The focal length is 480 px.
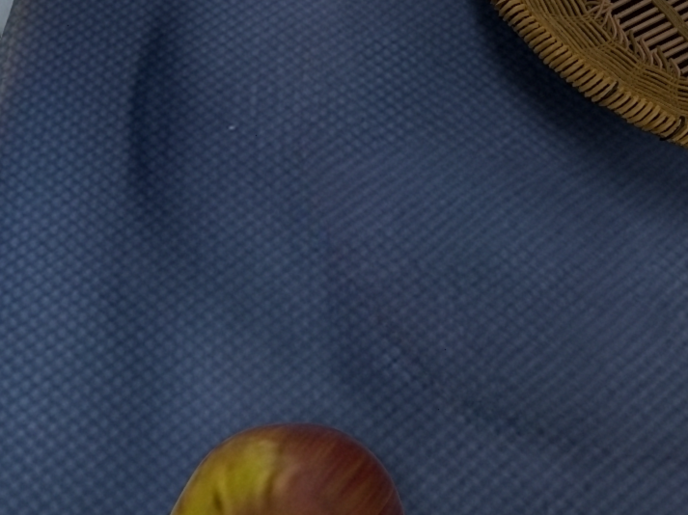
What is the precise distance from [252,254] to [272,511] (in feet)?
0.394

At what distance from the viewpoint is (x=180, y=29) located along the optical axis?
0.810 feet

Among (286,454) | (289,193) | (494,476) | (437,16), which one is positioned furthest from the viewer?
(437,16)

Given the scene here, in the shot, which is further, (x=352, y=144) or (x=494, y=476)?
(x=352, y=144)

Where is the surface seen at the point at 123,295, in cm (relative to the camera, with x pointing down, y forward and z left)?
(1.7, 20.5, 9.7)

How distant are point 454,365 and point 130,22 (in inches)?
9.11

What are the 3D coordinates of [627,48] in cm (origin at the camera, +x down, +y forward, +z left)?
(-10.0, 24.9, -13.7)

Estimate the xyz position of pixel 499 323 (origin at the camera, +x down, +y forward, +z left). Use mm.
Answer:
(29, 211, -67)

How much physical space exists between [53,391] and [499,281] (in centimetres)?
19.8

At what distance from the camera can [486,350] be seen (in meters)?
0.207

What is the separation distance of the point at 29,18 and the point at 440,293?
0.248 meters

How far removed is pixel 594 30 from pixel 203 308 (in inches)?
8.98

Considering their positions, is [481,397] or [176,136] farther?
[176,136]

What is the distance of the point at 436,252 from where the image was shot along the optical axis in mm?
219

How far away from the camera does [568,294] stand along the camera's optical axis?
0.710ft

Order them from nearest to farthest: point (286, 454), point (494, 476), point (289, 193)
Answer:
point (286, 454)
point (494, 476)
point (289, 193)

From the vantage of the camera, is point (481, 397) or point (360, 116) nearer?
point (481, 397)

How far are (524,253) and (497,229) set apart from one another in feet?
0.052

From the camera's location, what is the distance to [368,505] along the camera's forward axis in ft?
0.406

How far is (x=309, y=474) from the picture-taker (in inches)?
4.87

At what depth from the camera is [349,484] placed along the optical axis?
4.92 inches

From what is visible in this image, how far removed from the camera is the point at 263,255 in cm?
21.4

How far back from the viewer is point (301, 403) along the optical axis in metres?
0.196
